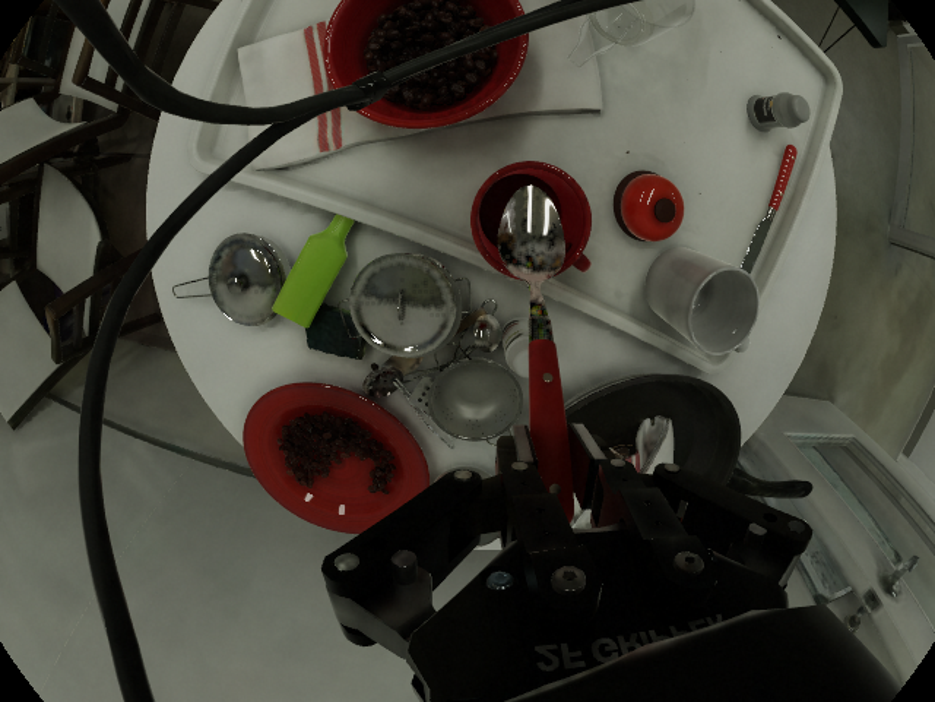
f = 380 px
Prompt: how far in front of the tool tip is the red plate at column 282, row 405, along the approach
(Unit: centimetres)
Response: About 23.7 cm along the axis.

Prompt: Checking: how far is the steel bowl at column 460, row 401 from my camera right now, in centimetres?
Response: Roughly 41.6 cm.

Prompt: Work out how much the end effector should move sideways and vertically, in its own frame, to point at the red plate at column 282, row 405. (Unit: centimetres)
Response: Shift 26.3 cm left and 7.3 cm down.

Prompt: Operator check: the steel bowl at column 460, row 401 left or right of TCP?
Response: Looks like left.

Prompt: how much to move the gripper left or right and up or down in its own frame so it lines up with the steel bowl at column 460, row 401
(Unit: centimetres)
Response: Go 4.9 cm left and 6.3 cm down.

